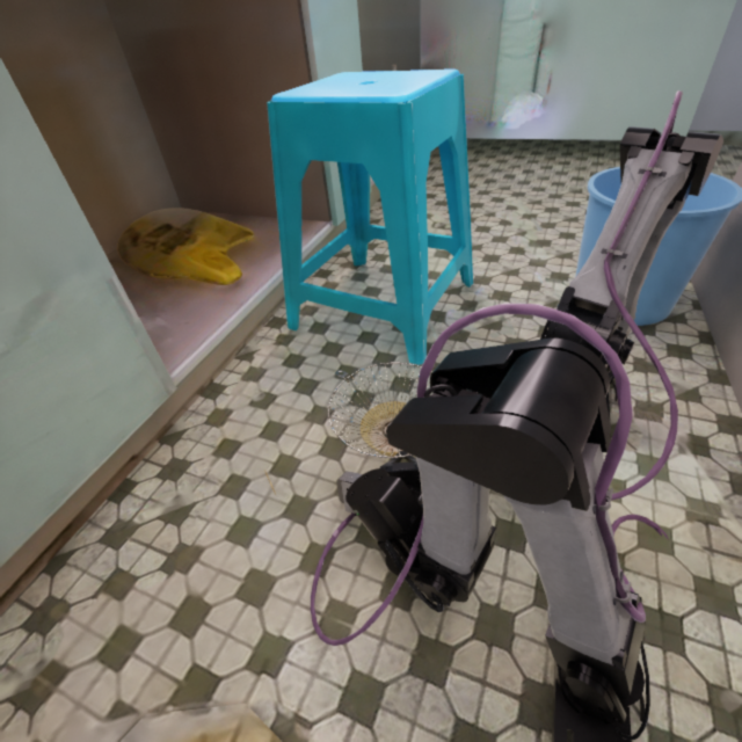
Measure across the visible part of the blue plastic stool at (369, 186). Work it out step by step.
Actual size ~ 45.6 cm
Endpoints: (364, 71), (376, 318)
Size in pixels = sqrt((376 - 364)**2 + (318 - 71)**2) = 247 px
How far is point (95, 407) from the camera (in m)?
0.619
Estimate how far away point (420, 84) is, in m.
0.700
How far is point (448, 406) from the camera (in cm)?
27.8
